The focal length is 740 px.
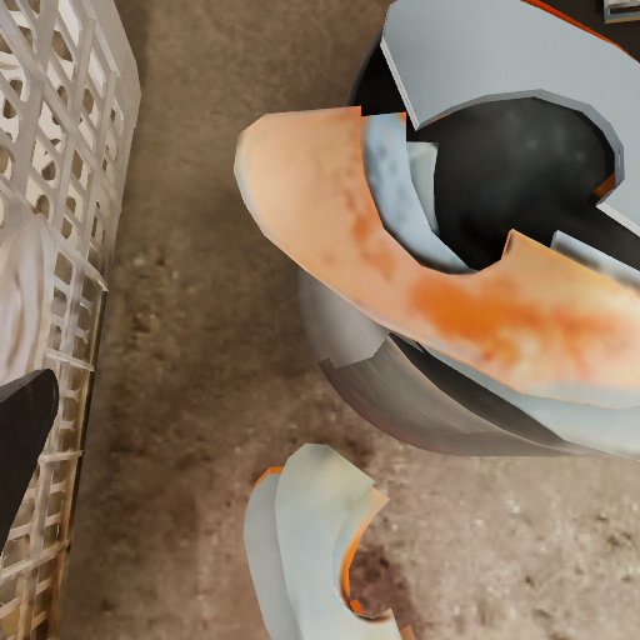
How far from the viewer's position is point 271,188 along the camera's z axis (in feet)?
0.78

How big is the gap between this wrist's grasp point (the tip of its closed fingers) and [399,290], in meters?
0.10

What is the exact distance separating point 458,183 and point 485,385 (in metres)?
0.07

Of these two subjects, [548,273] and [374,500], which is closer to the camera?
[548,273]

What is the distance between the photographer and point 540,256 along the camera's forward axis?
239 millimetres

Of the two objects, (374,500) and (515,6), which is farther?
(374,500)

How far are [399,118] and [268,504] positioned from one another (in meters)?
0.22

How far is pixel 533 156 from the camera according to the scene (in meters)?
0.25

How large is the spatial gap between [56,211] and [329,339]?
0.476ft

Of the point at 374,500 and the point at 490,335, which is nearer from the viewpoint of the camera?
the point at 490,335

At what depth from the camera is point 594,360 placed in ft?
0.77

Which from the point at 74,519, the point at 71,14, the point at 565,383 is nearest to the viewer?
the point at 565,383

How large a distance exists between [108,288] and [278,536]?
7.42 inches

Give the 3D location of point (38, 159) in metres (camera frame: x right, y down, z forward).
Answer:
(-0.175, -0.100, 0.457)

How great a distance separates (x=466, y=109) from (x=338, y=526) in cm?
22.4

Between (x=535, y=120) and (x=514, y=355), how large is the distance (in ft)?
0.28

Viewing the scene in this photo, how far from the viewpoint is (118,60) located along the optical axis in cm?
40.5

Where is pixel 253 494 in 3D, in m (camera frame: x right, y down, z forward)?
(-0.035, 0.092, 0.387)

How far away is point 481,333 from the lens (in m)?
0.23

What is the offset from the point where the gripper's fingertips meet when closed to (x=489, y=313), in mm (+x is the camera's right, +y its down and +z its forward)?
(49, -6, 99)

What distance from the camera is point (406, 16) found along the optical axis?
0.24m

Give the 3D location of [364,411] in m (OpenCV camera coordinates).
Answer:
(0.026, 0.054, 0.434)

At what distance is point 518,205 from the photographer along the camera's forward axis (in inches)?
9.88

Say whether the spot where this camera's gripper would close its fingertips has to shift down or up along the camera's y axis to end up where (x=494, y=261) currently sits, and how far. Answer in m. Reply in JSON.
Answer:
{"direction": "up", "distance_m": 0.023}

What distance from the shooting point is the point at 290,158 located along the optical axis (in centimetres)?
23.9

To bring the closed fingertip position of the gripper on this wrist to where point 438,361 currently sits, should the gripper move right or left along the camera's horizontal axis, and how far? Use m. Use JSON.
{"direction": "right", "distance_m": 0.033}

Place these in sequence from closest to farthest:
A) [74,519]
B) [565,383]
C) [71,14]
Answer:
[565,383] < [71,14] < [74,519]
